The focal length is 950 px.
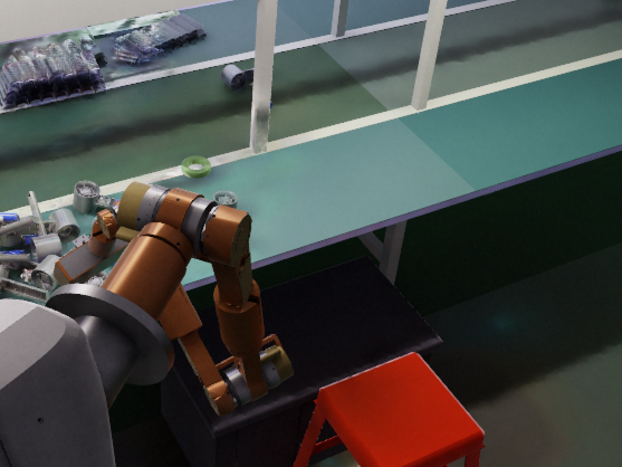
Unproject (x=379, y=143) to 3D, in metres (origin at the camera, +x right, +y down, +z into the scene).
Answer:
(0.167, -0.220, 2.335)

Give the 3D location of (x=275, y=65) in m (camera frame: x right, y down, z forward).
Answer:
(-0.097, -0.456, 2.576)

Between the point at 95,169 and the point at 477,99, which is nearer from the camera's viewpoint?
the point at 95,169

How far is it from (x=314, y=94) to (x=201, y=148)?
0.38 m

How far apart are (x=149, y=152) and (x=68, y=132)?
0.682 ft

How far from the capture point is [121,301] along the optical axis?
42.06 inches

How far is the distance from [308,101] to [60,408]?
1.60 metres

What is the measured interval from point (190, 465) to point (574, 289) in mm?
1403

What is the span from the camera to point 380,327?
2.44 meters

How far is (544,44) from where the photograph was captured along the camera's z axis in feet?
9.17

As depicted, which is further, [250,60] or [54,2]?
[250,60]

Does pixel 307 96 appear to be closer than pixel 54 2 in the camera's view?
No

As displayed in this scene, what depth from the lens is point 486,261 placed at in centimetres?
317.9

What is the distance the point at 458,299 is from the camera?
302.9 centimetres

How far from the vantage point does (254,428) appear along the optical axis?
225.2cm

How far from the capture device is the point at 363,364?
2.34 metres

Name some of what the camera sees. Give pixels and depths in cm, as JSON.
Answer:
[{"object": "red stool", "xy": [380, 430], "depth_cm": 205.8}, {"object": "grey fan housing", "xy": [239, 79], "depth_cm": 245.0}]

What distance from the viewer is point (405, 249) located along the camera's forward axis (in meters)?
3.19
